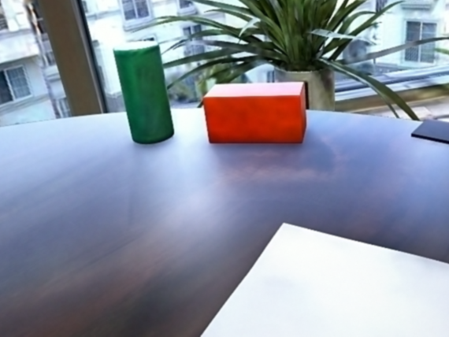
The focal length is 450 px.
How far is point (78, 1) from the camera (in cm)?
71.2
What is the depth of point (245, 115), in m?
0.275
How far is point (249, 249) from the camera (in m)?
0.187
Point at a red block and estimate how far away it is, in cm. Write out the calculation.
Position in the image: (250, 121)
Edges: (204, 112), (306, 112)
Size in pixels = 306 − 204 = 102 px
Physical size ≈ 6.3 cm
Distance = focal length × physical size ÷ size in pixels = 450 × 6.3 ÷ 102 = 27.8 cm
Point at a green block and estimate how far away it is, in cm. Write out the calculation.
Position in the image: (139, 83)
Edges: (135, 41), (152, 143)
Size in pixels = √((152 − 135)² + (143 − 41)²) = 103 px
Physical size ≈ 6.5 cm
Distance = focal length × physical size ÷ size in pixels = 450 × 6.5 ÷ 103 = 28.4 cm
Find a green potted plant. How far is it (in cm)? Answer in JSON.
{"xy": [291, 3], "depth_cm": 64.2}
